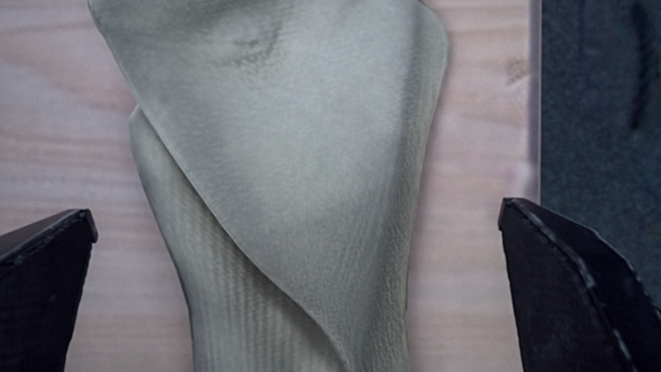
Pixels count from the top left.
From this vantage point, how far off is the spot at pixel [246, 204] in inches? Format: JSON
=> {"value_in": 4.0}
depth from camera for the spot at pixel [122, 24]
In inches, please. Format: JSON
=> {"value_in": 4.0}
Depth to the spot at pixel [224, 201], please. In inches, please. Format: JSON
=> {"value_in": 3.9}
camera to the spot at pixel [334, 194] longer than camera to the spot at pixel [516, 237]? Format: JSON
=> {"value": true}
In this image, is the spot at pixel [215, 31] over 8 inches away from the camera? Format: JSON
=> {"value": false}
How far away does the spot at pixel [399, 210] sit from the point where this was shot in inches? Format: JSON
=> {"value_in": 5.0}
